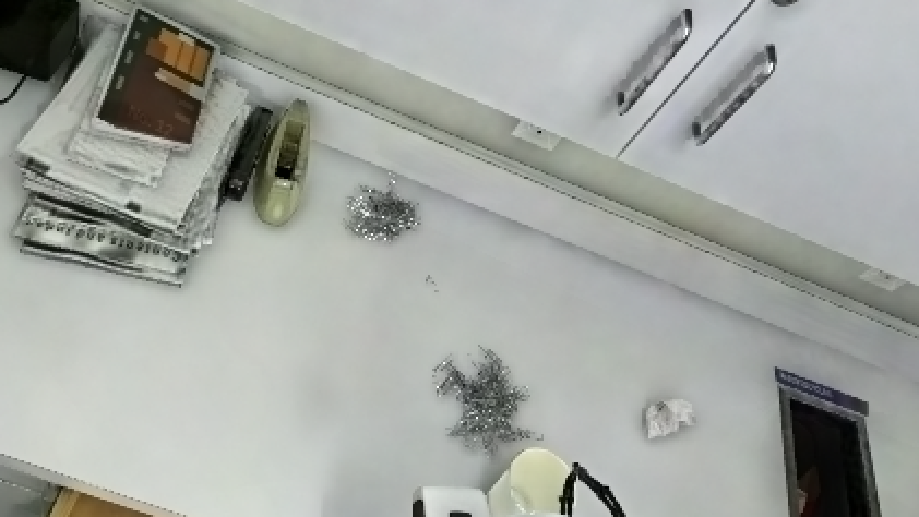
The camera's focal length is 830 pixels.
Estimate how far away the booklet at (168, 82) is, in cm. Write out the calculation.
Physical span ~ 12.7 cm
Edge pixels: (113, 65), (206, 95)
Span in pixels = sqrt((206 - 113)**2 + (95 - 65)**2) = 98 px
Depth = focal length * physical span / span in pixels = 830 * 12.7 / 98 = 107.6 cm
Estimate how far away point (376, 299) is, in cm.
116.8
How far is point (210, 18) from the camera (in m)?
1.196
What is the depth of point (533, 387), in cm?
117.1
